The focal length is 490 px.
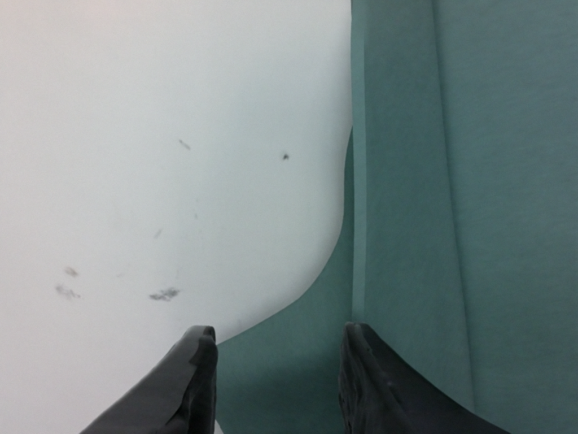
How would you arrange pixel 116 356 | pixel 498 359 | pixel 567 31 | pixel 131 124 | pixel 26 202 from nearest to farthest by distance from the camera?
pixel 567 31 → pixel 498 359 → pixel 131 124 → pixel 26 202 → pixel 116 356

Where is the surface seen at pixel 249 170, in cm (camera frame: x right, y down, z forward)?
(-1.8, -2.1, 22.2)

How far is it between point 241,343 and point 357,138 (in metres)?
0.156

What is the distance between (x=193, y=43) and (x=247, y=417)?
0.643ft

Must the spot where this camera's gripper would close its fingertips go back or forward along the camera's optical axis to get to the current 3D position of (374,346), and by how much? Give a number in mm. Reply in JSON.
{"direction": "back", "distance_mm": 19}

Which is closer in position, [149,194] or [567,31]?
[567,31]

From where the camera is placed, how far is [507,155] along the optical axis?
0.530 feet

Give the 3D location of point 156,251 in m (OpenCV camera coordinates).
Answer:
(-0.070, 0.018, 0.257)

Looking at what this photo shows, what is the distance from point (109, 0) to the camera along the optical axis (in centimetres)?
20.8

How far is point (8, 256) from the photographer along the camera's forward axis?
0.291 metres

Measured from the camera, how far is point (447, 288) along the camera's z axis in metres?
0.168

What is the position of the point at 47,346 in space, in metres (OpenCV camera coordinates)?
(-0.156, 0.084, 0.315)

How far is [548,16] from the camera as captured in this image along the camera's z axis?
0.144 metres

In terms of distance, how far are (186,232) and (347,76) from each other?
0.112 metres

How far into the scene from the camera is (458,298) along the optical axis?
178 mm

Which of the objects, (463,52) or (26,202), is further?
(26,202)

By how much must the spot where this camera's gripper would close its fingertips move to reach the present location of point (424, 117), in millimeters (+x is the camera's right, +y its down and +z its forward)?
(42, -63, 29)

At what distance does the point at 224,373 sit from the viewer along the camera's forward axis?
25.0cm

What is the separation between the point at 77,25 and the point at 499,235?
197mm

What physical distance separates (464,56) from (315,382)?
6.13 inches

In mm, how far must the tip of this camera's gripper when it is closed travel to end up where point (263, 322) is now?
120

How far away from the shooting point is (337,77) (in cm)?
19.4

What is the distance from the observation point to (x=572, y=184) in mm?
163

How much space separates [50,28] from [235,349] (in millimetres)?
174

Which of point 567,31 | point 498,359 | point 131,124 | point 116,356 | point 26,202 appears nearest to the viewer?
point 567,31

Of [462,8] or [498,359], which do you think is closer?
[462,8]

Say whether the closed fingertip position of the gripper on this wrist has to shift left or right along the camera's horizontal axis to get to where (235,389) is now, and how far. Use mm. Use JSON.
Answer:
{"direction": "left", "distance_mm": 27}
